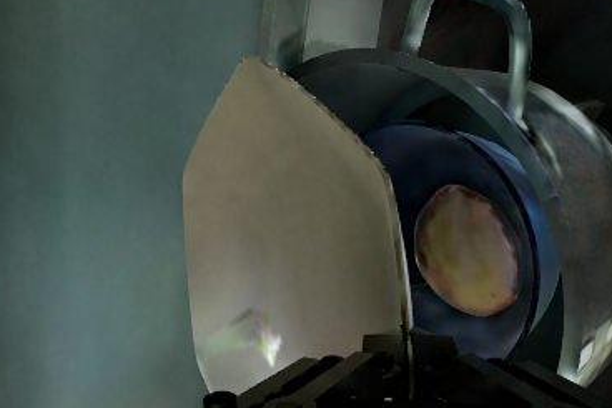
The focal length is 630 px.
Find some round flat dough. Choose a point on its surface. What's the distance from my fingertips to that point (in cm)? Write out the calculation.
Where the fingertips would meet: at (403, 331), depth ≈ 23.2 cm
Round flat dough: at (488, 248), depth ≈ 42.1 cm
Ahead = object depth - fingertip depth = 42.1 - 23.2 = 18.9 cm
Right of the fingertips ≈ 7.9 cm
Down from the fingertips ≈ -0.3 cm
Total distance = √(ahead² + right² + down²) = √(18.9² + 7.9² + (-0.3)²) = 20.5 cm
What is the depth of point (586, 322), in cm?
29.3
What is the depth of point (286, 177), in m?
0.32
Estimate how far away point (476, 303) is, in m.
0.43
